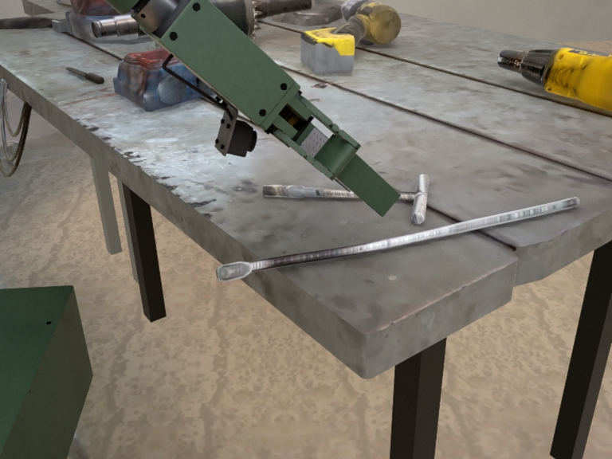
- Is the thin hanging hose @ (22,117) at less than 0.5m from the camera?
= No
- Tell me the distance from the viewpoint to the long thin metal rod @ (264,264). Use meters.
= 0.541
- How far does the yellow heat gun @ (576,76) lie from the point of view of this shot in meters?
= 0.894
- As seen in the photo, which lies farther from the camera: the point at (555,209) or the point at (329,141)?
= point at (555,209)
- How distant is the yellow heat gun @ (576,76) from the thin hanging hose @ (22,117) in meters?
= 0.870
- In this photo, does the point at (313,36) lie less than 1.8m from the point the shot was taken from?
= Yes
- Quick one: depth of the point at (56,292) in meters?
= 1.496
- The point at (566,65) farther than the point at (288,259) by in meters?
= 0.359
